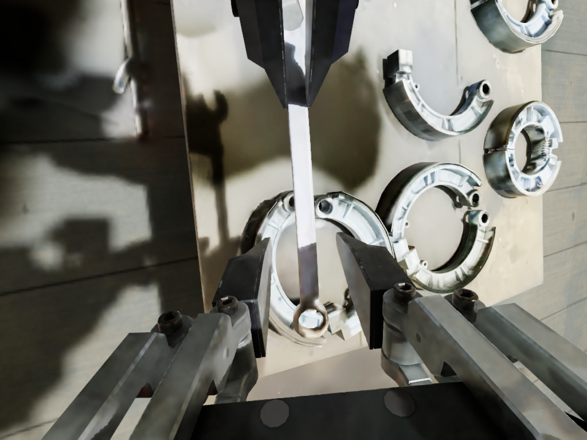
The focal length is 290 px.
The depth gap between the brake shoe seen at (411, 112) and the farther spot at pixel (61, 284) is 119 millimetres.
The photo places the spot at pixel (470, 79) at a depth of 315 millimetres.
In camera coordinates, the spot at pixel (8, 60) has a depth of 349 millimetres.
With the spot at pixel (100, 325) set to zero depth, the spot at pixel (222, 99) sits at -189 millimetres.
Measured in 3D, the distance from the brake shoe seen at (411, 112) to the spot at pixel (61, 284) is 466 millimetres.
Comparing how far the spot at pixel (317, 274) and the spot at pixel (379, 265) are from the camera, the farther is the spot at pixel (317, 274).
